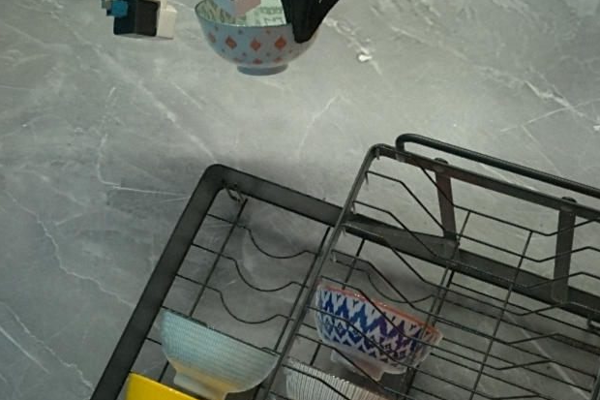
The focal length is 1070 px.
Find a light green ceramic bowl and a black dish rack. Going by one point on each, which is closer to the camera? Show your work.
Light green ceramic bowl: pixel (190, 345), depth ≈ 92.2 cm
Black dish rack: pixel (248, 184), depth ≈ 104.8 cm
Compare the depths: 92.2 < 104.8
Closer to the camera: light green ceramic bowl
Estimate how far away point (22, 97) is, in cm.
122.2
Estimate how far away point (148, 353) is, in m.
1.048
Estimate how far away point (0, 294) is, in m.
1.112
